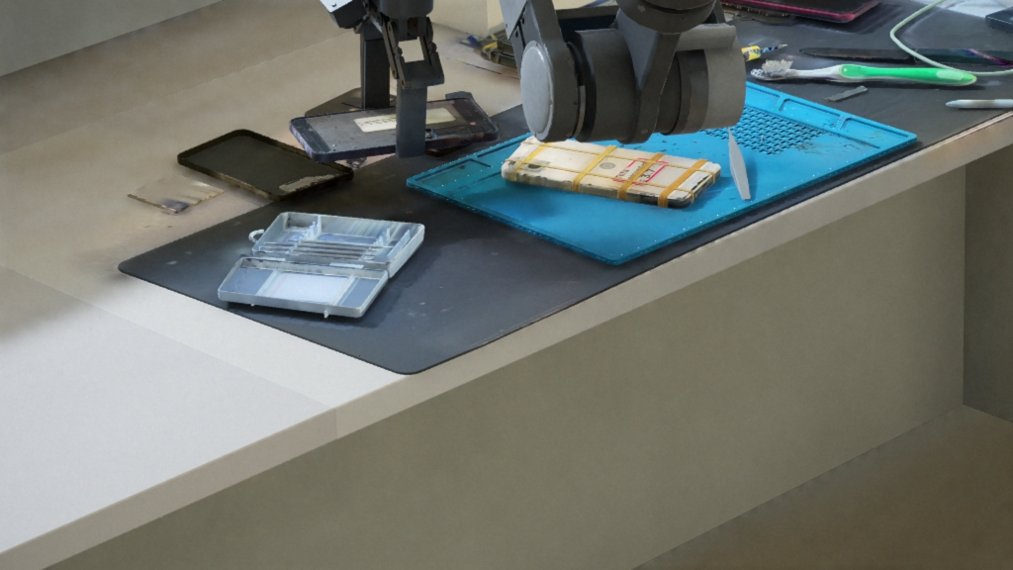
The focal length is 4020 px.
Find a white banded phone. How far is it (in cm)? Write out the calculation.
Position in the image: (596, 179)
Endpoints: (510, 156), (709, 187)
Apparent span = sqrt((709 - 510)^2 + (187 - 156)^2) = 201 px
True span: about 16.3 cm
Depth = focal length * true span / apparent span = 4020 * 16.3 / 201 = 326.0 cm
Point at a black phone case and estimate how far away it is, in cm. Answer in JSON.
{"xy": [230, 161], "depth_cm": 317.9}
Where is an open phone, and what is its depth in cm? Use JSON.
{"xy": [319, 136], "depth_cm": 304.4}
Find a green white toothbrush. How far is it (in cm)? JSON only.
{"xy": [844, 72], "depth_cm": 328.4}
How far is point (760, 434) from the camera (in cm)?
424.4
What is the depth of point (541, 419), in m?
3.989
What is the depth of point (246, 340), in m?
2.871
